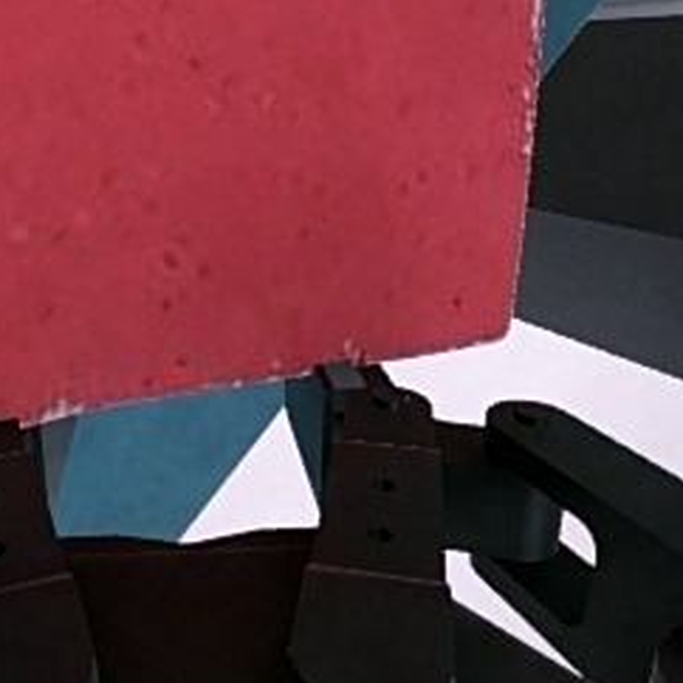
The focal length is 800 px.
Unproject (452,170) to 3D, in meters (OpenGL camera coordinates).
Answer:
(0.017, 0.028, -0.134)

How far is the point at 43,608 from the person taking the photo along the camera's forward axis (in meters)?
0.062

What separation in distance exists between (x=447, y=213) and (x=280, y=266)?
0.102 feet

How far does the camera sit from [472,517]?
0.381 ft

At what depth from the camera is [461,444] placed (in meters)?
0.118

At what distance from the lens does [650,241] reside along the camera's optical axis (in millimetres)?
389

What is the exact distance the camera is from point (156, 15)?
10.1cm

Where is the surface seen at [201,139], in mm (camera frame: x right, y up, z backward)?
(-20, 28, -109)

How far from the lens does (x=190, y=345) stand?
11.7cm

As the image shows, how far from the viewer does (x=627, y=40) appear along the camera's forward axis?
1.567 ft

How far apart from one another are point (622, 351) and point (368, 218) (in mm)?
423

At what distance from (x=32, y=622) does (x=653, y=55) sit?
472mm

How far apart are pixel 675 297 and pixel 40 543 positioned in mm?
394

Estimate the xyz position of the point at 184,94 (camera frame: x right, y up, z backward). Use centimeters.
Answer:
(-2.2, 3.4, -10.6)

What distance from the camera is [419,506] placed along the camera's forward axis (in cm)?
8.5

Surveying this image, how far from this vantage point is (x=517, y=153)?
14.0cm
